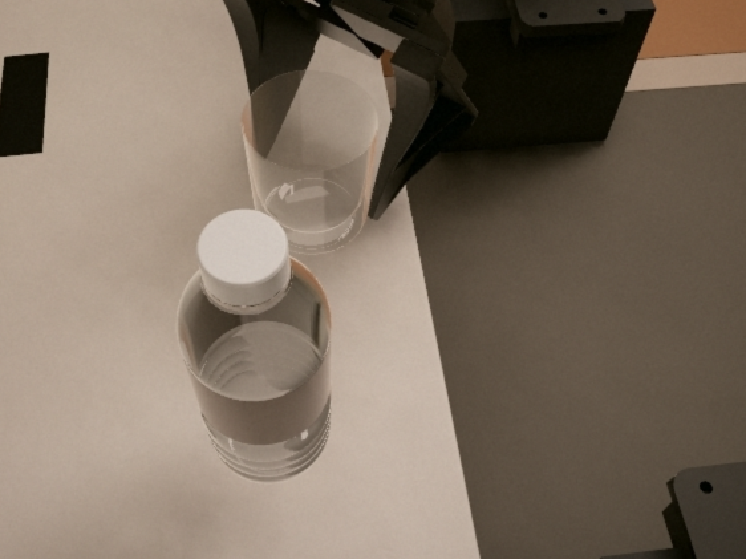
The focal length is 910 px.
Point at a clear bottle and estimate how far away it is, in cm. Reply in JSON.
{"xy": [246, 352], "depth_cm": 31.2}
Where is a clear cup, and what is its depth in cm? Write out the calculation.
Position in the image: (324, 148)
Edges: (309, 70), (309, 253)
Span in pixels = 253 - 70 = 183 px
Actual span ≈ 9.6 cm
Depth = focal length × actual span / span in pixels = 910 × 9.6 / 183 = 47.7 cm
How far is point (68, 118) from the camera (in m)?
0.554
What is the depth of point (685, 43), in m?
0.806
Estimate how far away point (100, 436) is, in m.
0.443
